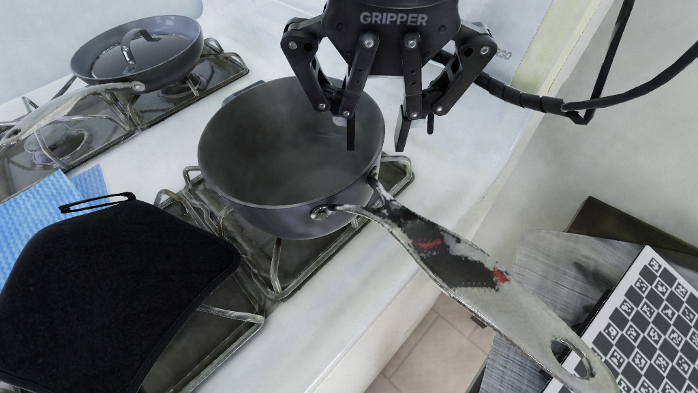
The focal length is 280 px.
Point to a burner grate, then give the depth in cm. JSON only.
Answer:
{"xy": [275, 255], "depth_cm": 27.7}

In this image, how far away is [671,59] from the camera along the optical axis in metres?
0.343

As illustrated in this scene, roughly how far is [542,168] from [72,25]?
97.9 cm

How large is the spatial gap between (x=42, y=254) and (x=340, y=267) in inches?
10.25

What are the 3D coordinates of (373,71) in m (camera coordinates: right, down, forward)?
(0.017, -0.086, 0.194)

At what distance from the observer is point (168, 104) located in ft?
1.771

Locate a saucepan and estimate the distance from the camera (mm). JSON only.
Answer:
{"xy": [302, 196], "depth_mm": 311}

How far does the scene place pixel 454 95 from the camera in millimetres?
204

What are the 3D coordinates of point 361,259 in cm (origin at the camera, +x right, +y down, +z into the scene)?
(1.4, 6.8, 30.5)

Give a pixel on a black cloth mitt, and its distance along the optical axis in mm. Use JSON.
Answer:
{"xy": [67, 322], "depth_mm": 232}

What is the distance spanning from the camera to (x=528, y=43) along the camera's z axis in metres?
0.216

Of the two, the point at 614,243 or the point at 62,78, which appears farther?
the point at 62,78

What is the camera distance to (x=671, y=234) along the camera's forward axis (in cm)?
46.3

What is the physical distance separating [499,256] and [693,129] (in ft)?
1.753

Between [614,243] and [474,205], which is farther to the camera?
[614,243]

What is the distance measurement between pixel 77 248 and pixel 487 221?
0.810 meters

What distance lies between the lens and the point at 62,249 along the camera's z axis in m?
0.244

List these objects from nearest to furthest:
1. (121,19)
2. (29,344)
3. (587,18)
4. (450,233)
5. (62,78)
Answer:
(450,233), (587,18), (29,344), (62,78), (121,19)

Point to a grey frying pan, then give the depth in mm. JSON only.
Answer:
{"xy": [138, 86], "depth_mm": 423}

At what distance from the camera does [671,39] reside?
1.090 ft

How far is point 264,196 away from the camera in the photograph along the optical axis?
0.315 m
